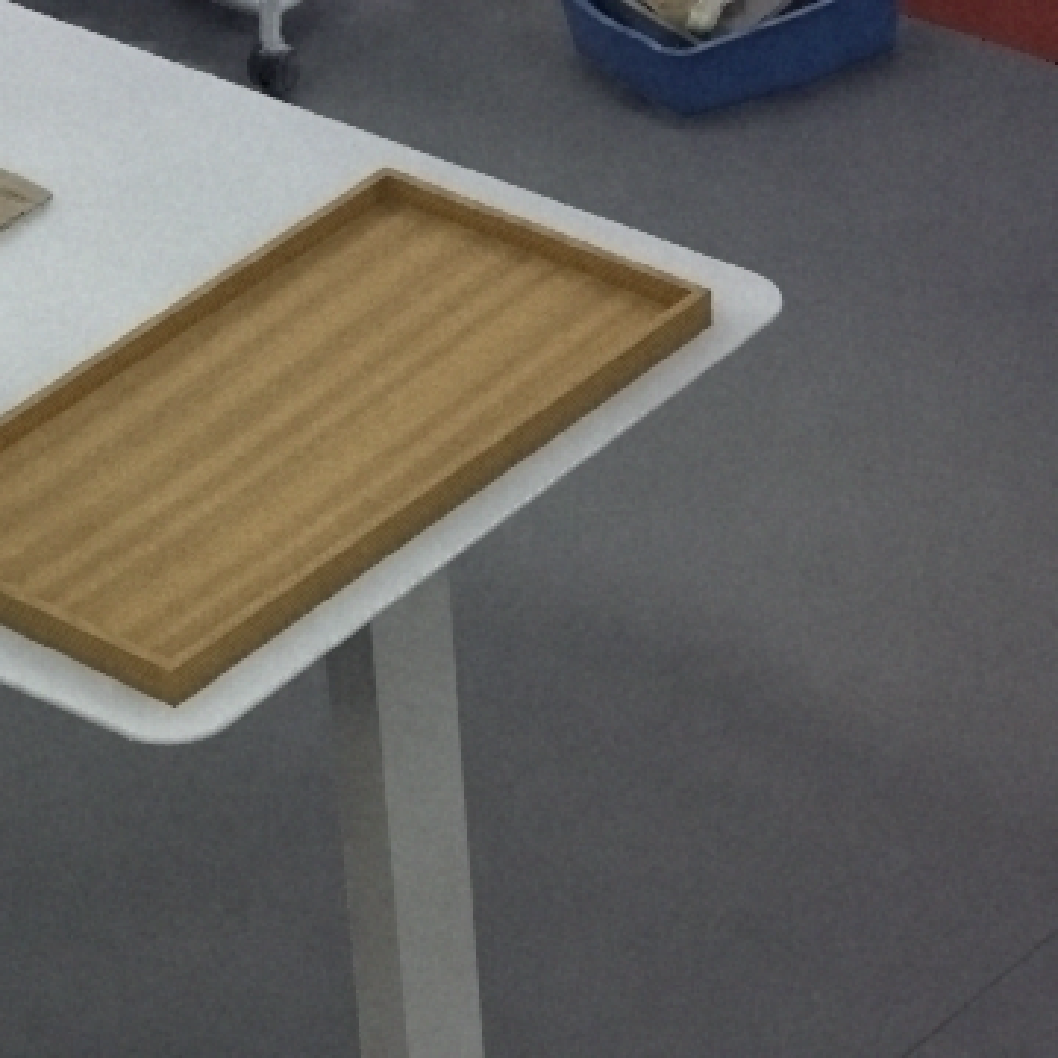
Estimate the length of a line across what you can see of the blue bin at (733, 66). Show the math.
True span ≈ 26.7 cm
Edges: (587, 58), (866, 58)
Span in pixels = 866 - 587 = 279 px
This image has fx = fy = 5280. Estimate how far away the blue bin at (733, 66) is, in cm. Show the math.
Distance = focal length × true span / span in pixels = 5280 × 26.7 / 279 = 505.3 cm
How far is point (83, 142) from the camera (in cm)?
344.3
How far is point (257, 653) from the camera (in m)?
2.95
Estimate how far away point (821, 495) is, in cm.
444.5
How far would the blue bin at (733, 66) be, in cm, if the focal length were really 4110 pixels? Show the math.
Distance = focal length × true span / span in pixels = 4110 × 26.7 / 279 = 393.3 cm
